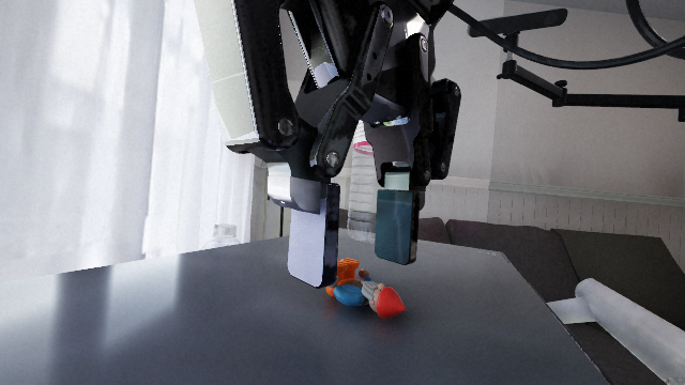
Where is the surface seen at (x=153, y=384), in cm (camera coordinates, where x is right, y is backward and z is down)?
(-4.2, -5.5, 4.2)

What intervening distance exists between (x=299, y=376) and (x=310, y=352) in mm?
10

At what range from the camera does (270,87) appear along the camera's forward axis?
0.07 m

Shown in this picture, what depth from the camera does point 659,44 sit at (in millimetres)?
145

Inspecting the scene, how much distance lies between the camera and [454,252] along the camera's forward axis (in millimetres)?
240

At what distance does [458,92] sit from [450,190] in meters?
1.78

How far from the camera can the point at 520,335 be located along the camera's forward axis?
0.09 metres

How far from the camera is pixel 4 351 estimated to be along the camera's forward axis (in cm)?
6.1

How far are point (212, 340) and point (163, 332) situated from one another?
16 mm

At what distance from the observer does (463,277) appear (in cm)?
16.0

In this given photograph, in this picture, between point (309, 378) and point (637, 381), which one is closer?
point (309, 378)

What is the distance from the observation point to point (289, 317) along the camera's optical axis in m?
0.09

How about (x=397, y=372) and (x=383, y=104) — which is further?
(x=383, y=104)

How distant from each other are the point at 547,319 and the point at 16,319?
0.618ft

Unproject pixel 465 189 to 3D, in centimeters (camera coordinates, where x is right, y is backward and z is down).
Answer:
(87.3, -178.7, -1.9)

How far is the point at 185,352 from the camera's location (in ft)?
0.22

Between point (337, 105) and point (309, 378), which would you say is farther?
point (337, 105)
